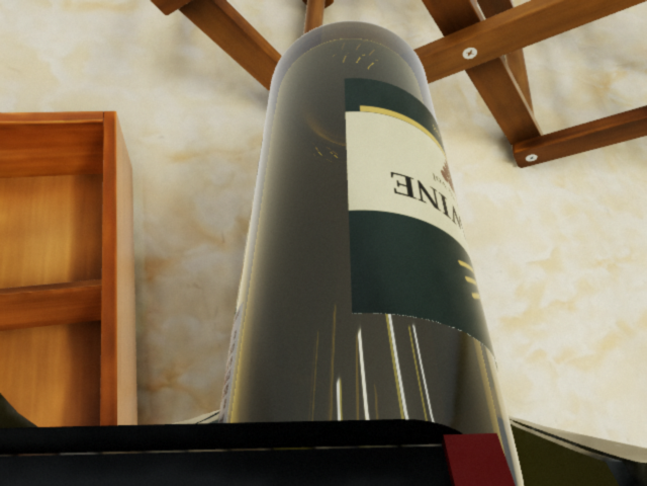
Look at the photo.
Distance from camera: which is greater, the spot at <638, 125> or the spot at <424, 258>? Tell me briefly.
The spot at <638, 125> is further.

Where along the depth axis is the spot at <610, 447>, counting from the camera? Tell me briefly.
9.2 centimeters or so.

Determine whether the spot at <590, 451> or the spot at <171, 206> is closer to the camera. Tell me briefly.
The spot at <590, 451> is the nearer one.

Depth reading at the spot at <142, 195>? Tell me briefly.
Looks like 27.7 centimeters.

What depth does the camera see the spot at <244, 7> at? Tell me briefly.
36.0 centimeters from the camera.

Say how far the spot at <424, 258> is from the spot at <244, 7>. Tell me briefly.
Somewhere around 30.6 centimeters.

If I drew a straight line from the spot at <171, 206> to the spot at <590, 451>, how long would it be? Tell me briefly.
Close to 23.8 centimeters.

